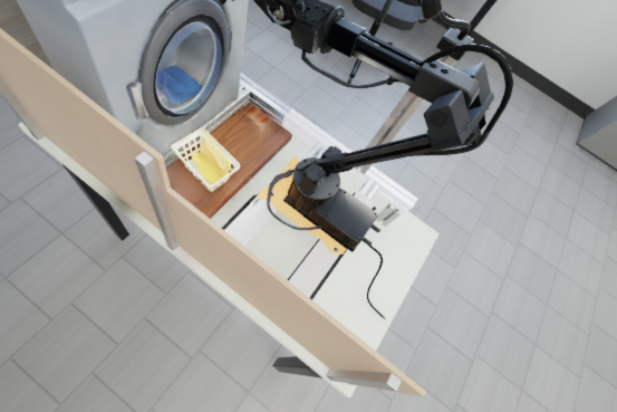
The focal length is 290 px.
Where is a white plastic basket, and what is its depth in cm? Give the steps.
Location: (227, 154)
Edge pixels: (184, 137), (227, 180)
Size in the image = sqrt((227 - 184)**2 + (180 - 137)**2) = 61 px
Real size ~ 15.3 cm
Depth = focal length * real size / size in the image = 290 * 15.3 / 61 = 72.7 cm
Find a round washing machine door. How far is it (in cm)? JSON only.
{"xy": [194, 70], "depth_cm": 61.4}
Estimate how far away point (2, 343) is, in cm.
127.9
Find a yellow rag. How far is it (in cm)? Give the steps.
Location: (209, 168)
Edge pixels: (198, 171), (219, 150)
Size in the image = sqrt((219 - 198)**2 + (171 - 150)**2) = 30 px
Real size ~ 7.7 cm
Depth = focal length * real size / size in the image = 290 * 7.7 / 30 = 74.4 cm
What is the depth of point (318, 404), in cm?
141.6
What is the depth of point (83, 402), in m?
1.254
